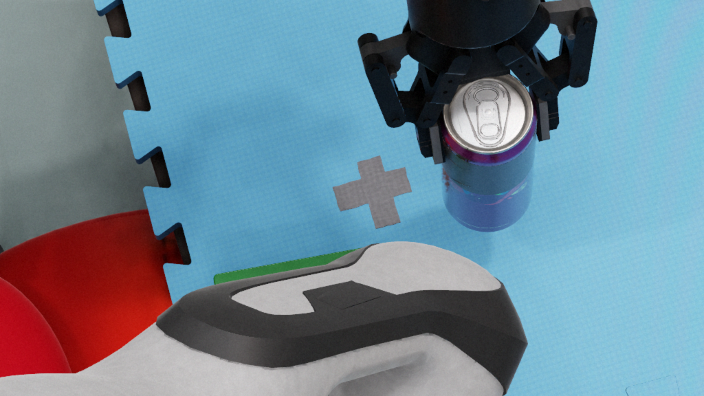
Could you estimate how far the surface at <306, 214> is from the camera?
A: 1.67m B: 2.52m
A
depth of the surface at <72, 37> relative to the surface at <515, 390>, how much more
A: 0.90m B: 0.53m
B
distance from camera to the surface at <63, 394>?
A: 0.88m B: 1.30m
A
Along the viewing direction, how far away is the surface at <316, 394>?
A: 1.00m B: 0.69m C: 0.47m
A
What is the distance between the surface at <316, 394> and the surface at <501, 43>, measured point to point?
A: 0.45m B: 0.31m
A
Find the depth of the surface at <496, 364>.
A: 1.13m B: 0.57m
A
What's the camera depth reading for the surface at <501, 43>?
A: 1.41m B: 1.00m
A
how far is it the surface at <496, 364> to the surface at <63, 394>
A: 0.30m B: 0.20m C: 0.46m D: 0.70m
A
